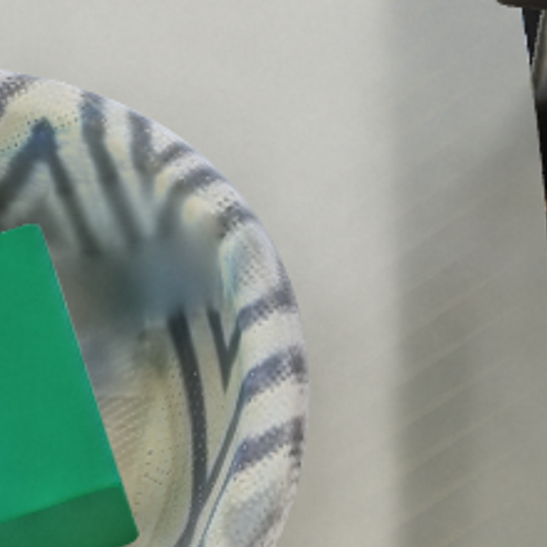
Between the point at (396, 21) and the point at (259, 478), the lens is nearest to the point at (259, 478).
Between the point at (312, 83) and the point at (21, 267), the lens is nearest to the point at (21, 267).
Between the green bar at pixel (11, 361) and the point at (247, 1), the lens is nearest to the green bar at pixel (11, 361).
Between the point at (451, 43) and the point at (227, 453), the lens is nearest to the point at (227, 453).
